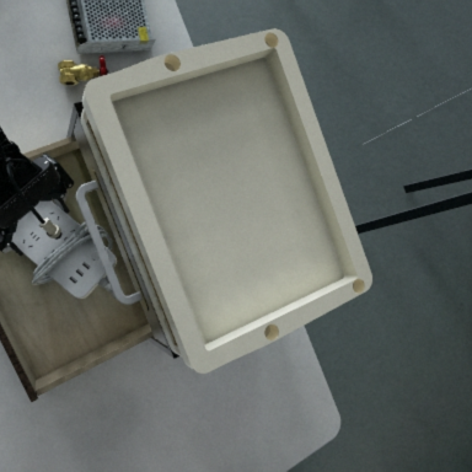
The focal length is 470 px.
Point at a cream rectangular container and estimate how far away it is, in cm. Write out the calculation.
Pixel: (220, 173)
Endpoints: (174, 51), (277, 339)
Size in the image = √((277 − 174)² + (339 − 51)²) = 306 px
Actual size ≈ 36.2 cm
Depth = focal length × actual size ÷ size in the image = 470 × 36.2 ÷ 306 = 55.6 cm
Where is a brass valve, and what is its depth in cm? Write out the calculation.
Pixel: (76, 73)
Endpoints: (60, 74), (106, 68)
Size in the image = √((106 − 60)² + (74 − 68)²) = 46 px
Actual size ≈ 7.5 cm
Depth = focal length × actual size ÷ size in the image = 470 × 7.5 ÷ 46 = 76.6 cm
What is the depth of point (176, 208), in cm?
55.4
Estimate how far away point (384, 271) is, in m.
1.934
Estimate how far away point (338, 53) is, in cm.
191.1
